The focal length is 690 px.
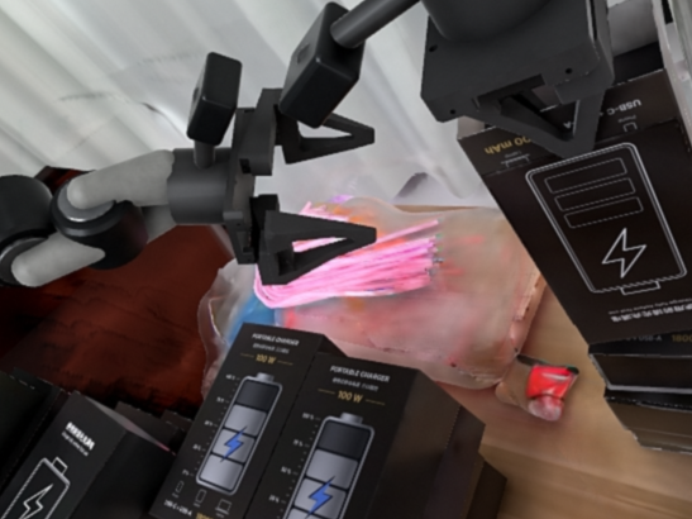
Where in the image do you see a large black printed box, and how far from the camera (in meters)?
(366, 498), 0.464 meters

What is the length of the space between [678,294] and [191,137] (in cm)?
31.4

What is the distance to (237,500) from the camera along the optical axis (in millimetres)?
520

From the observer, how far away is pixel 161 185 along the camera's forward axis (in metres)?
0.482

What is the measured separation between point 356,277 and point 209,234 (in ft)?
3.563

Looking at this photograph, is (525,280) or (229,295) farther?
(229,295)

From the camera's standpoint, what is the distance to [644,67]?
351 mm

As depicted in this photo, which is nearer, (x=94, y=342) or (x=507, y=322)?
(x=507, y=322)

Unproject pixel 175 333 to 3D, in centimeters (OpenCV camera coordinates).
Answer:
(-41.5, 18.0, 167.0)

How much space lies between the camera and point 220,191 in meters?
0.482

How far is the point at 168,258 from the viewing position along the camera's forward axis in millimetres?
1857

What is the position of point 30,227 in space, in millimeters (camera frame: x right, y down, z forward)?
(-213, -22, 463)

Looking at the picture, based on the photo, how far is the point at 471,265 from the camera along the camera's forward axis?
79.8cm

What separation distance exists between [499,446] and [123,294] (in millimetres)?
1405

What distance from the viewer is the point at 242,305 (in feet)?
2.945

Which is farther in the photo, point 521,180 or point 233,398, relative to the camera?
point 233,398

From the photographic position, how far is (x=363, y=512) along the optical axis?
0.459 metres

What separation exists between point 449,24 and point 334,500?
1.092ft
